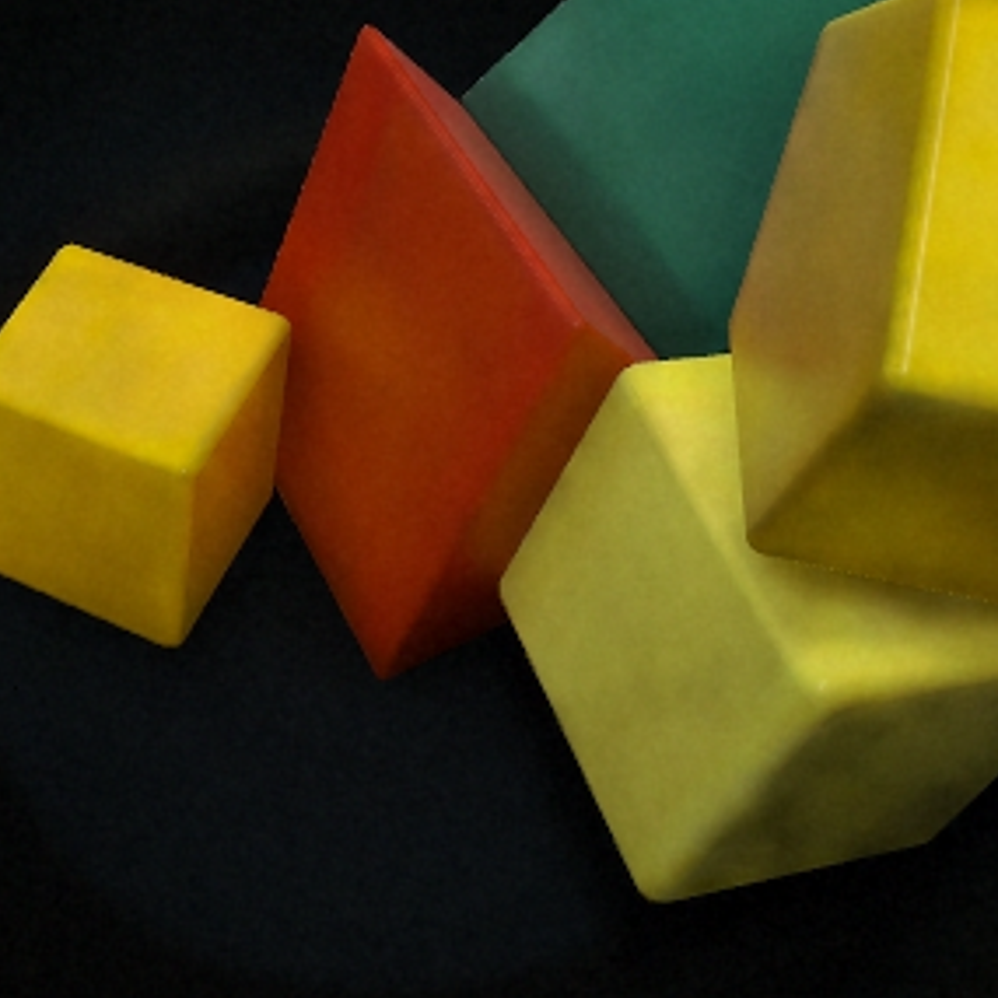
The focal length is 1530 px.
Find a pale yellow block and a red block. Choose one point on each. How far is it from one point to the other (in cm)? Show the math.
Pale yellow block: at (625, 597), depth ≈ 12.2 cm
Red block: at (435, 278), depth ≈ 13.2 cm
Offset in the image plane ≈ 3.1 cm
Depth offset = 13.2 - 12.2 = 1.0 cm
Distance = sqrt(offset in the image plane^2 + depth offset^2) = sqrt(3.1^2 + 1.0^2) = 3.3 cm
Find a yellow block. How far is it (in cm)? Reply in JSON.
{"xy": [968, 225], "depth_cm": 8.8}
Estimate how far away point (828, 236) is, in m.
0.10
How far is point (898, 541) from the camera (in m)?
0.10
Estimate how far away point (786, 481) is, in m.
0.10
